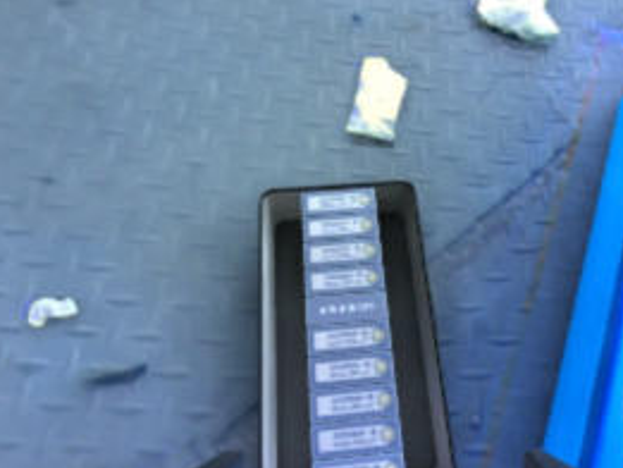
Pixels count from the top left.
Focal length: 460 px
1. From where the camera stands, is the crumpled white paper located at <512, 5> or the small box located at <368, 438> closer?
small box
2. Which is farther out, the surface at <586, 149> or the surface at <120, 44>?
surface at <120, 44>
3. I'd like to know which is nearer the camera: the white paper scrap located at <368, 106> or the surface at <502, 423>.
surface at <502, 423>
4. please estimate depth for the surface at <523, 60>
Give it in inches.
14.2
5. depth of the surface at <605, 72>
Give it in inches.
13.8
6. Range to the surface at <187, 101>, in inches?
14.7
